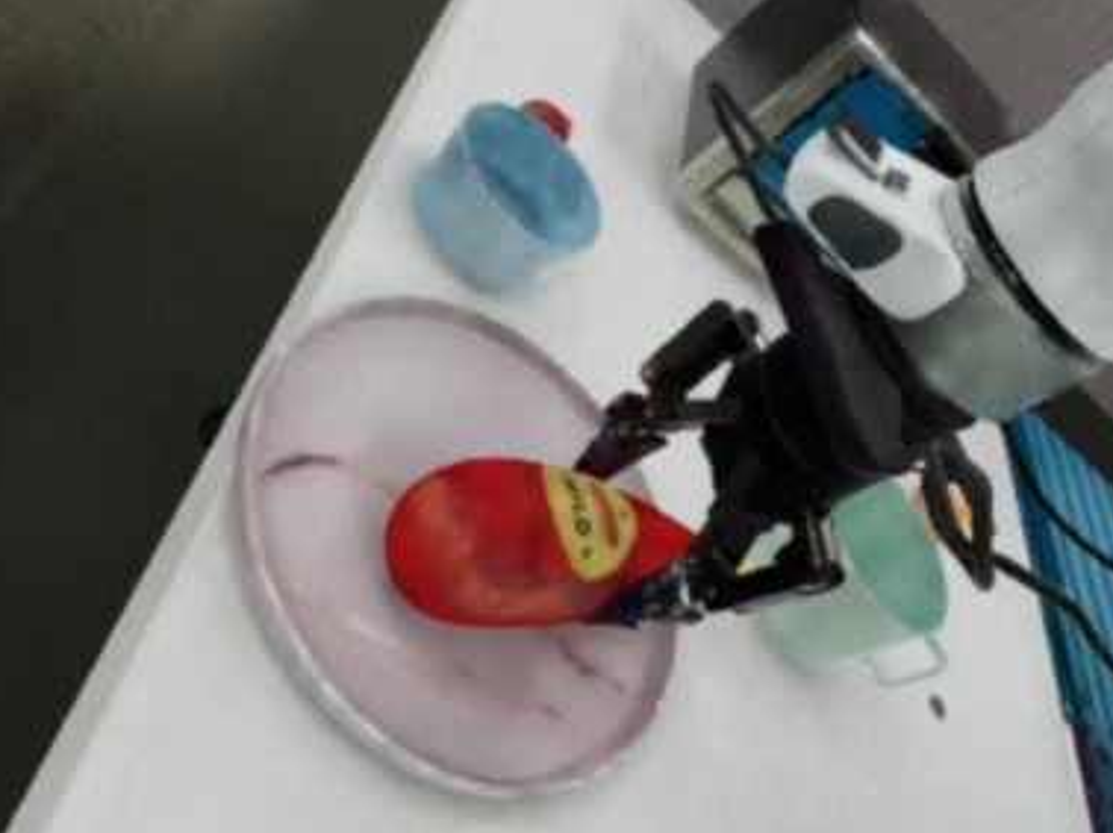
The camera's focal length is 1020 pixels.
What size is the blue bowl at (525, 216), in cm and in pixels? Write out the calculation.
True size ≈ 9.9 cm
Opposite edges: (447, 141), (564, 258)
Apparent size = √((564 - 447)² + (258 - 141)²) = 165 px
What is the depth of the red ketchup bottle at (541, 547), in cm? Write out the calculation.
True size ≈ 7.7 cm
Opposite edges: (541, 465), (541, 626)
Apparent size = 626 - 465 = 161 px
Depth = focal length × true size / apparent size = 1020 × 7.7 / 161 = 48.8 cm
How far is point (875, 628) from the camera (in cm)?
62.2
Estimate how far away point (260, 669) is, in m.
0.419
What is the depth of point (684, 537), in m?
0.548
